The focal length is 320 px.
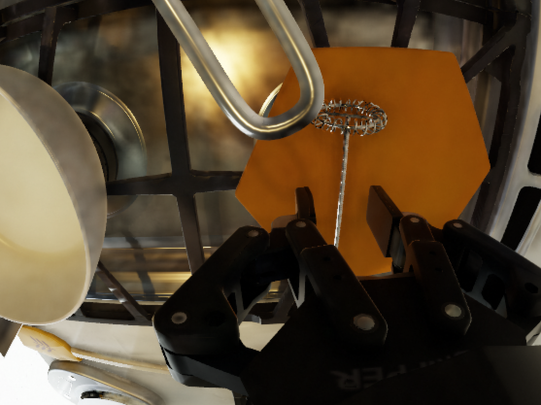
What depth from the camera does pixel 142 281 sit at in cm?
30.2

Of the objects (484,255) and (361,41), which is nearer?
(484,255)

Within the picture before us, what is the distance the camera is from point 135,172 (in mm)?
271

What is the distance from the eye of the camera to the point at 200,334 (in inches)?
2.91

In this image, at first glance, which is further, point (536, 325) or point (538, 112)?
point (538, 112)

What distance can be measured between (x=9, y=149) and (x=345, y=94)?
0.759 feet

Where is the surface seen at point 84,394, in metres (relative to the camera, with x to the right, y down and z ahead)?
(-0.281, 0.291, 0.360)

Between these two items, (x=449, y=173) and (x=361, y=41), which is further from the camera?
(x=361, y=41)

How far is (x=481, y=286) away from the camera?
0.102 meters

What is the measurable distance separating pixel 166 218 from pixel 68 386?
13.99 inches

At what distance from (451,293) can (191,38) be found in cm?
9.2

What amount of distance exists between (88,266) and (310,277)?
0.394 feet

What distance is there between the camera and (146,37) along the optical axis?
219mm

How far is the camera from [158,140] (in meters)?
0.262

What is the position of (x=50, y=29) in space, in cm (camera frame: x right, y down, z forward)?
(-13.7, -10.7, 14.3)

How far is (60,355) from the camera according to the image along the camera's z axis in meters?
0.349

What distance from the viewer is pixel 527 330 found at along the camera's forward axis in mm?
71
